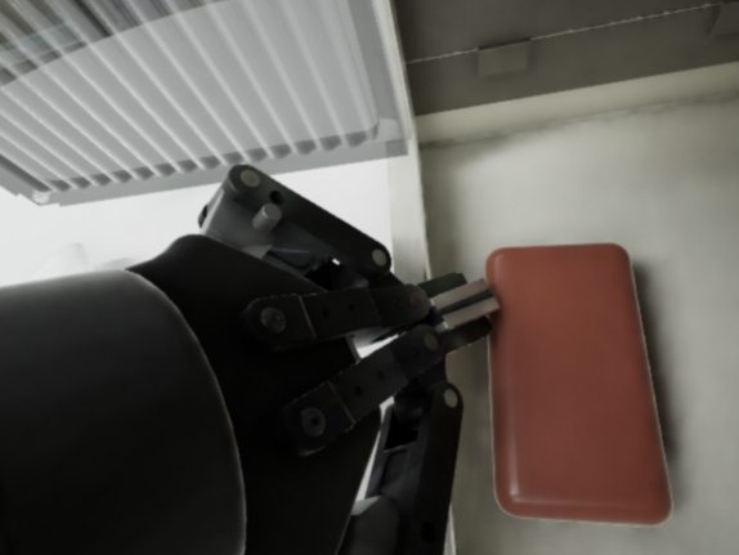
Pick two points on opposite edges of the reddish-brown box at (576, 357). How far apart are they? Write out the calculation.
Physical size ≈ 9.6 cm
Endpoints: (572, 244), (584, 522)
Size in pixels = √((584 - 572)² + (522 - 244)²) = 278 px
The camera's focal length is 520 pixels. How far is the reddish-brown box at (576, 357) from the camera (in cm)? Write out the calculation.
Distance from the camera = focal length · physical size / size in pixels = 520 · 9.6 / 278 = 18.0 cm
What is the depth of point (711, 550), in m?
0.180
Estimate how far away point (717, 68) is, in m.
0.237
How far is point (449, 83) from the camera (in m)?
0.240
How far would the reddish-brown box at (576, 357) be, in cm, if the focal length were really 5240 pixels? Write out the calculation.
Distance from the camera = focal length · physical size / size in pixels = 5240 · 9.6 / 278 = 180.9 cm
